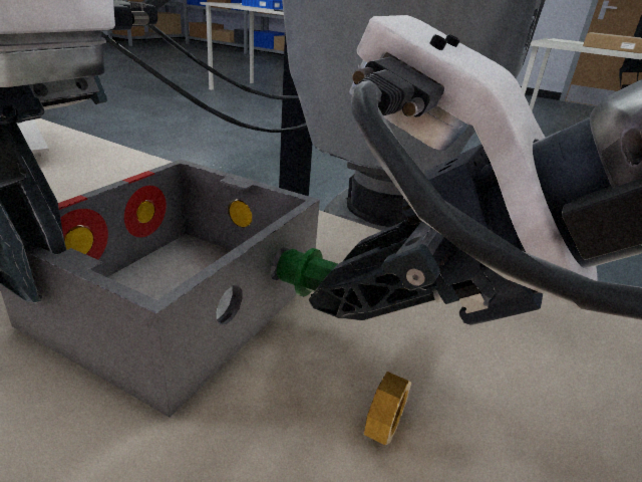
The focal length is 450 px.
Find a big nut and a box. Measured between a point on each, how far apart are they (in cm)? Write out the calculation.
Big nut: pixel (382, 409), depth ~ 17.9 cm
Box: pixel (199, 285), depth ~ 18.4 cm
Gap in the image plane ~ 8.8 cm
Depth gap = 18.4 - 17.9 = 0.5 cm
Straight-line distance = sqrt(gap in the image plane**2 + depth gap**2) = sqrt(8.8**2 + 0.5**2) = 8.8 cm
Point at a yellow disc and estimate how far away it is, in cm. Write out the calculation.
Pixel: (238, 209)
Opposite edges: (240, 200), (240, 226)
Apparent size = 226 - 200 = 26 px
Actual size ~ 1.8 cm
Depth = focal length * actual size / apparent size = 450 * 1.8 / 26 = 31.2 cm
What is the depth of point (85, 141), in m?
0.49
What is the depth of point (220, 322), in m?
0.21
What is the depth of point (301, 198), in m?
0.27
